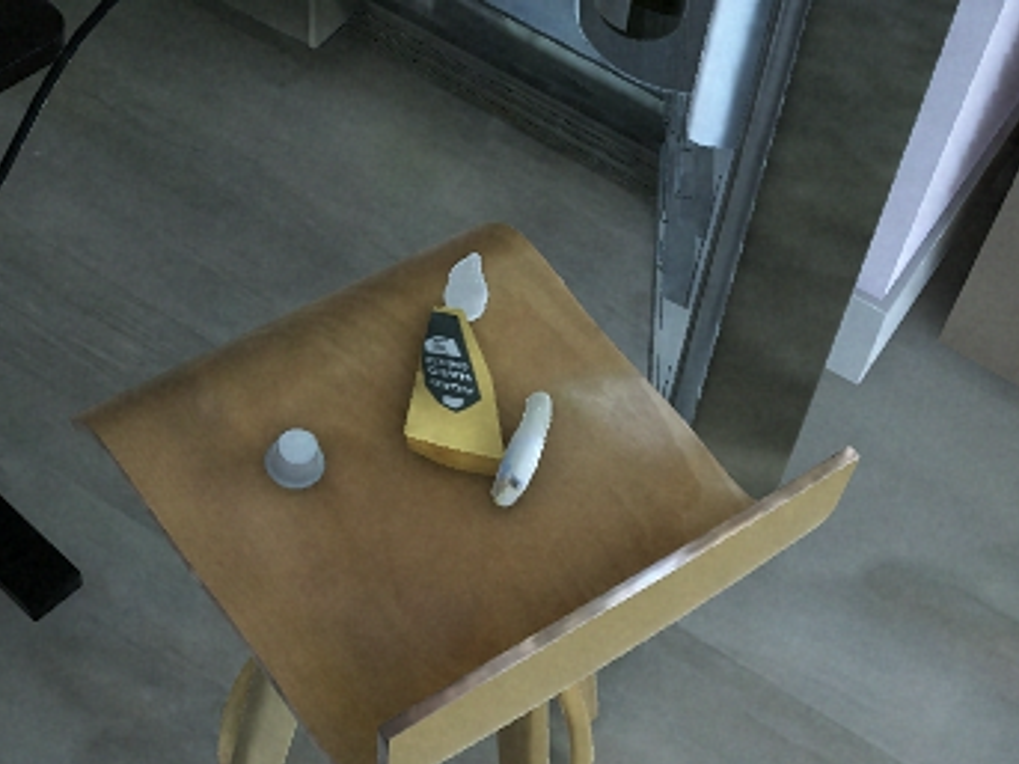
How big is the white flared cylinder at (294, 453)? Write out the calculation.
Real size ~ 3.8 cm
Endpoints: (294, 428), (294, 486)
Apparent size = 486 - 428 = 58 px
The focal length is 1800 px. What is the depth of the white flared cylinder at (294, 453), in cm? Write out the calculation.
Distance from the camera = focal length * real size / apparent size = 1800 * 3.8 / 58 = 117.9 cm
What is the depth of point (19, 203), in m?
2.014
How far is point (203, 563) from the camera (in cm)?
113.7
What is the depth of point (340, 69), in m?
2.196
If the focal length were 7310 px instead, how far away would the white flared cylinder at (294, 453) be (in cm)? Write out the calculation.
Distance from the camera = focal length * real size / apparent size = 7310 * 3.8 / 58 = 478.9 cm
